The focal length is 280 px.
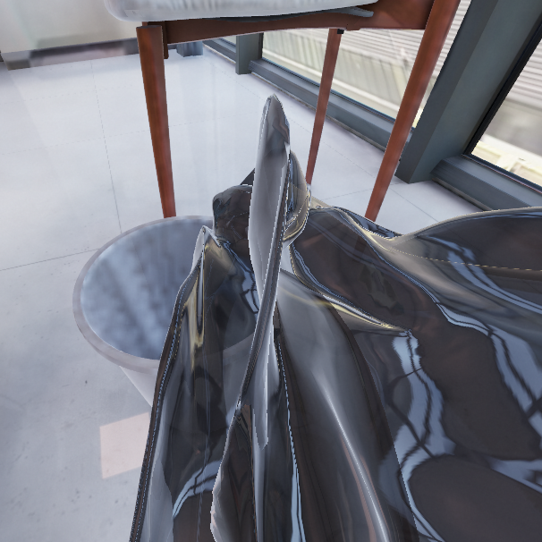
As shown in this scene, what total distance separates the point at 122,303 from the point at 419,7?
0.56m

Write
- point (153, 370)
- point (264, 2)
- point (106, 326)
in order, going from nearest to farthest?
point (153, 370) < point (106, 326) < point (264, 2)

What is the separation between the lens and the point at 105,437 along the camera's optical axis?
33.5cm

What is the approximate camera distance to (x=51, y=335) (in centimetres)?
45.7

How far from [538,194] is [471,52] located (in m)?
0.36

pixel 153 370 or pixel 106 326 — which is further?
pixel 106 326

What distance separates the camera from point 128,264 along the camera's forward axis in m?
0.34

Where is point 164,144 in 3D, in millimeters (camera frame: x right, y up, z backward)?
(-175, 171, -442)

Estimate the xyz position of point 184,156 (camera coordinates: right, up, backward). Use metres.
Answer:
(-0.366, 0.383, -1.122)

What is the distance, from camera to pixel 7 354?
1.346 ft

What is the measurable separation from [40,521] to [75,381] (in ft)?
0.68

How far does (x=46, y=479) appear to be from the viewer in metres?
0.28

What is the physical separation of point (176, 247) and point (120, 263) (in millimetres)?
81

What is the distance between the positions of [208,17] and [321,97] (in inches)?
19.53

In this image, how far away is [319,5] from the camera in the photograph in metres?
0.42

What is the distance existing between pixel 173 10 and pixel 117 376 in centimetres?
48.6

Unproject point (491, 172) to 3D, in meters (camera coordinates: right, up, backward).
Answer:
(0.538, 0.212, -0.991)

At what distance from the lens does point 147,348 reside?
413mm

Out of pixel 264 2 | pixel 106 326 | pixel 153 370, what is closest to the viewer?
pixel 153 370

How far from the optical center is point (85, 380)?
1.309 ft

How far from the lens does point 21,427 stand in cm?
32.1

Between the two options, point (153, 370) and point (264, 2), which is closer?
point (153, 370)
